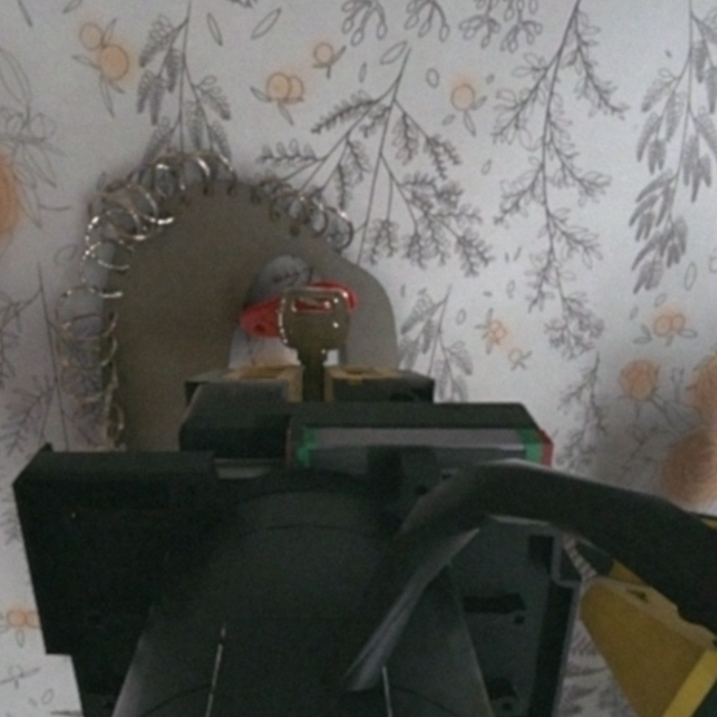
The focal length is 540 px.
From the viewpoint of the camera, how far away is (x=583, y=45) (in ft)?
0.648

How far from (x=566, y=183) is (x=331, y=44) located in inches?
4.17

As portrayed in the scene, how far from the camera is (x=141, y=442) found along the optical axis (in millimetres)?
227

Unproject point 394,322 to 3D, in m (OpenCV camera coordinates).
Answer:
(0.014, -0.016, 0.223)

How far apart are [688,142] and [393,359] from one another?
14.4cm

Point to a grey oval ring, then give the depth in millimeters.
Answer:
(161, 339), 213 millimeters

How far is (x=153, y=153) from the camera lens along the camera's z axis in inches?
7.56

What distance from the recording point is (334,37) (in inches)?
7.30

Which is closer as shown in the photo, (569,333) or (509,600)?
(509,600)

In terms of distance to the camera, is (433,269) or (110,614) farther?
(433,269)

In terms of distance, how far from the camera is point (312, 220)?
209 mm

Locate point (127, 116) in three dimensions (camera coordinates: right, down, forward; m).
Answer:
(-0.086, -0.090, 0.186)

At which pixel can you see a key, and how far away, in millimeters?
(303, 308), 200 millimeters

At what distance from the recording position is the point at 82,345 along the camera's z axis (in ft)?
0.708

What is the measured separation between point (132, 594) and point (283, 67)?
17.2 cm

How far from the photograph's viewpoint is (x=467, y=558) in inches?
4.32

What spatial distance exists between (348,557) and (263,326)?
0.475 ft

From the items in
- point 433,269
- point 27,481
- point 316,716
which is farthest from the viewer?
point 433,269

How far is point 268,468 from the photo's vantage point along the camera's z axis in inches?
4.09
